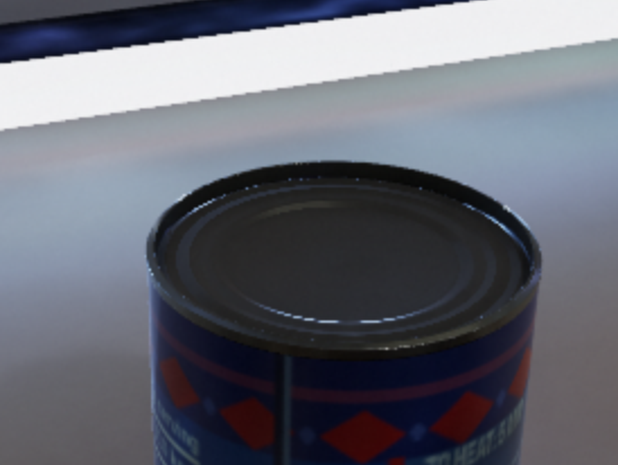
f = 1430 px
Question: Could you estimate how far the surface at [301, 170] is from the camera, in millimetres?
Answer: I'd estimate 300 mm.

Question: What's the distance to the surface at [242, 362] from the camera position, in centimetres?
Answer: It's 24.3 cm away.

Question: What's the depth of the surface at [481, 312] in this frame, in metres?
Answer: The camera is 0.253 m from the surface at [481, 312].

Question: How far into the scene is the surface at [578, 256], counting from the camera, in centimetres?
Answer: Looks like 50.6 cm.

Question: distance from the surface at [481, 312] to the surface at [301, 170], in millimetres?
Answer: Estimated: 63 mm.

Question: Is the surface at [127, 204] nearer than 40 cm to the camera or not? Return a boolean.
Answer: false

